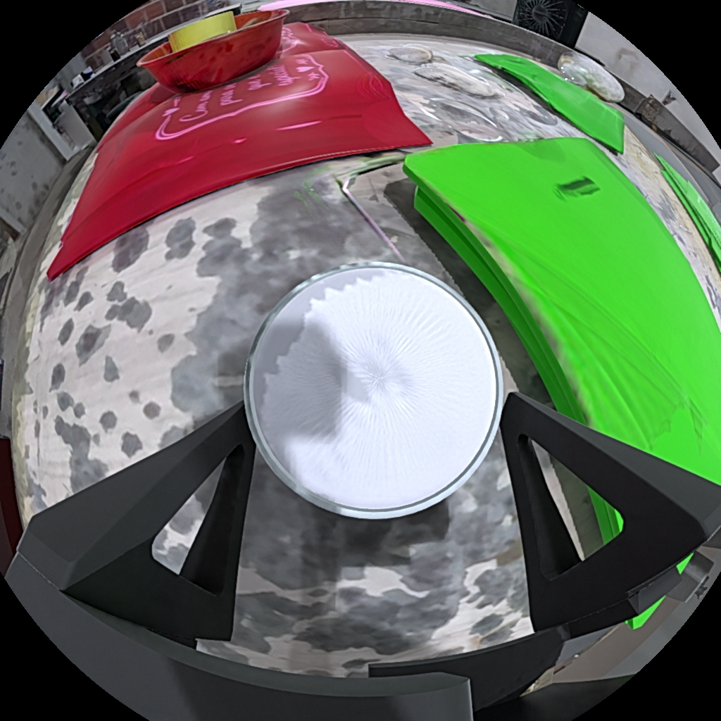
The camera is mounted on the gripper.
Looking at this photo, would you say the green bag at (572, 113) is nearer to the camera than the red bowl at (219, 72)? No
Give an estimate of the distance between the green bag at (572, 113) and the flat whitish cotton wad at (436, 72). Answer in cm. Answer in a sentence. The distance of the green bag at (572, 113) from the flat whitish cotton wad at (436, 72) is about 23.9 cm.
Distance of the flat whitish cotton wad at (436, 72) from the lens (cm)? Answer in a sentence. Along the camera's viewing axis, the flat whitish cotton wad at (436, 72) is 24.7 cm out.
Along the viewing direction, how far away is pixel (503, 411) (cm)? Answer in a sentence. The camera's distance to pixel (503, 411) comes out to 9.2 cm.
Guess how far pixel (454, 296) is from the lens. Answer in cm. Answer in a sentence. Pixel (454, 296) is at a depth of 8.8 cm.
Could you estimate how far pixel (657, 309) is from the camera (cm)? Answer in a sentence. From where the picture was taken, pixel (657, 309) is about 13.2 cm away.
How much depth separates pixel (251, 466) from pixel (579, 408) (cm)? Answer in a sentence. From the camera, pixel (579, 408) is more distant than pixel (251, 466) by 2.7 cm.
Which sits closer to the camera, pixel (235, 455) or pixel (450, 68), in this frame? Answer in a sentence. Of pixel (235, 455) and pixel (450, 68), the lower depth value goes to pixel (235, 455).
